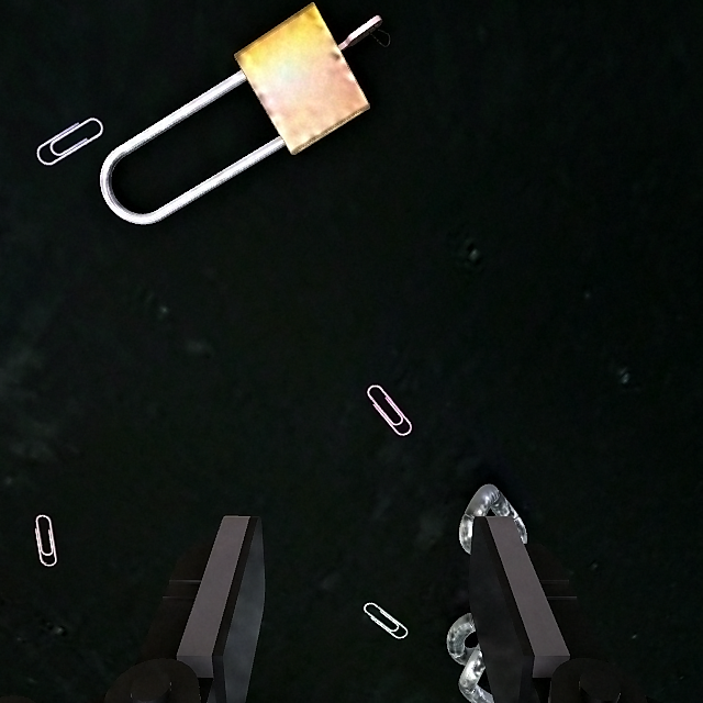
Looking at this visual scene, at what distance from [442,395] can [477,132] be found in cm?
10.7

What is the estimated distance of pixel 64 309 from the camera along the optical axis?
269 mm

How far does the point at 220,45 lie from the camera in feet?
0.775

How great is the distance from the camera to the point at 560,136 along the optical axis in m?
0.249

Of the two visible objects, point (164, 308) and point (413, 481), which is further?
point (413, 481)

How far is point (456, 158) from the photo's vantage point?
9.87 inches

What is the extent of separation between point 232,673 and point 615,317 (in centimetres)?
22.3

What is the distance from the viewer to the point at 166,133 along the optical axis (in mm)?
246

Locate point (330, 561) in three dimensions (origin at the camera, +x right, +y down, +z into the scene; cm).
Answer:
(-1.0, 9.9, 31.3)

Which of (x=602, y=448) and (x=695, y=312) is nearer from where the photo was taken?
(x=695, y=312)

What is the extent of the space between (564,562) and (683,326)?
0.404ft

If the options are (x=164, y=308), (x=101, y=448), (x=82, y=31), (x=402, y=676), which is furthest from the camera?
(x=402, y=676)

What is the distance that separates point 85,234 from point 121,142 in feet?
0.127

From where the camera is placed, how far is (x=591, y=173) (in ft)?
0.831

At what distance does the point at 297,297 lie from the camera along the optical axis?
26.9 centimetres

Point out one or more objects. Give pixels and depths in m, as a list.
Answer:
- padlock [290,55]: 0.228 m
- paper clip [64,134]: 0.244 m

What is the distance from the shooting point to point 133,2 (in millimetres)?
231

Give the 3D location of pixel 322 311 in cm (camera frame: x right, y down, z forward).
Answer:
(-1.2, -1.6, 27.1)
